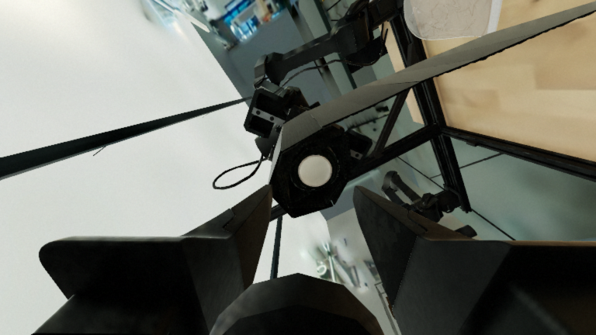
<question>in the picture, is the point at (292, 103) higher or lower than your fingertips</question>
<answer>The point at (292, 103) is higher in the picture.</answer>
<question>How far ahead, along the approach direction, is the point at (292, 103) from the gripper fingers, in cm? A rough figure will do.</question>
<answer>The point at (292, 103) is 31 cm ahead.</answer>
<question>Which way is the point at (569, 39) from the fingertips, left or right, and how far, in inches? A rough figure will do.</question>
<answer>It comes to 13 in to the right.</answer>
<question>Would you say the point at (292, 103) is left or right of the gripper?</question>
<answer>Left, no doubt.</answer>
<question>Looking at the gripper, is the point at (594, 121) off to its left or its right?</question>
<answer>Right, I think.</answer>
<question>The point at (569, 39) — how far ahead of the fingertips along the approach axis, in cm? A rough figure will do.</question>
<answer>18 cm from the fingertips.</answer>
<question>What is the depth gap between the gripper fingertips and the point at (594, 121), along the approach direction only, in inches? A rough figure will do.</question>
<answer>6 in forward.</answer>
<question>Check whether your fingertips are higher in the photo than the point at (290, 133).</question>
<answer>No.</answer>
